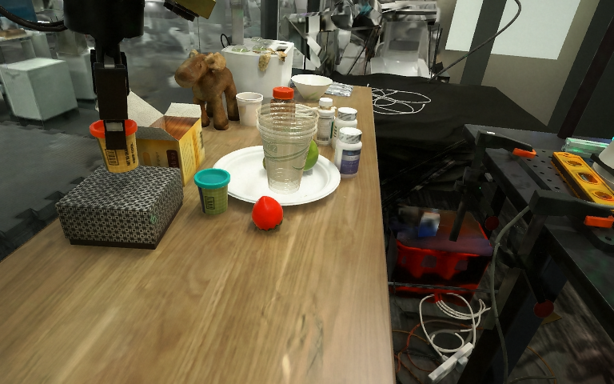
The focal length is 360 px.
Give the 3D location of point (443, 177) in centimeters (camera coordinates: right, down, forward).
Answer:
(53.2, -5.8, 142.3)

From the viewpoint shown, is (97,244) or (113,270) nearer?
(113,270)

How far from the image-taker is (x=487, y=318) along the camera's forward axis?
580 millimetres

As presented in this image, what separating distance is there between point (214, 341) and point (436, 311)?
1690mm

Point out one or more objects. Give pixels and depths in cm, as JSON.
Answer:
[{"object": "clear cup", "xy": [285, 164], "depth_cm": 55.8}, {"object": "white bowl", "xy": [312, 92], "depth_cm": 104.7}, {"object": "patterned box", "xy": [144, 217], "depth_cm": 43.4}]

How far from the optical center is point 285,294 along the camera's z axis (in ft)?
1.352

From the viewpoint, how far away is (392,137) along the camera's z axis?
4.698 feet

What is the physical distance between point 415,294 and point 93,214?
1.716m

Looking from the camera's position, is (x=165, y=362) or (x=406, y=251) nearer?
(x=165, y=362)

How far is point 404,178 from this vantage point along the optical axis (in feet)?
4.750

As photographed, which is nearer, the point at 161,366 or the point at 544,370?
the point at 161,366

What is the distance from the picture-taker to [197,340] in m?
0.353

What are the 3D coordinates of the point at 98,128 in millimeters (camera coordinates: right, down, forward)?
(-253, -77, 442)

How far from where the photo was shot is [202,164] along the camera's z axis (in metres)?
0.674

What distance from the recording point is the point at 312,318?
386 millimetres

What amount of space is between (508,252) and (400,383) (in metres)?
1.159

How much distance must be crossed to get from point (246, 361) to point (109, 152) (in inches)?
11.38

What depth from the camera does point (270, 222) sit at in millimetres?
494
